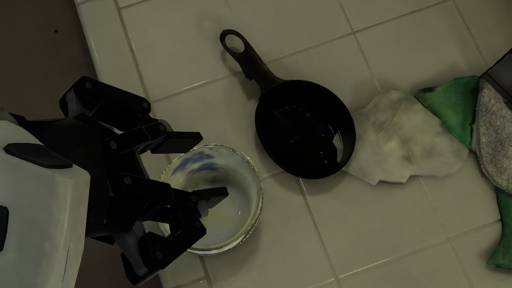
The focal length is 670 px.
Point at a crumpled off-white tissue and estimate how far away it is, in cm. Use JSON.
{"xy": [381, 139], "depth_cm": 63.1}
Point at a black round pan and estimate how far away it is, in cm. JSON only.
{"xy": [307, 121], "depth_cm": 65.7}
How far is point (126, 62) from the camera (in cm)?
69.1
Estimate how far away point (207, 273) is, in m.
0.622
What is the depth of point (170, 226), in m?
0.439
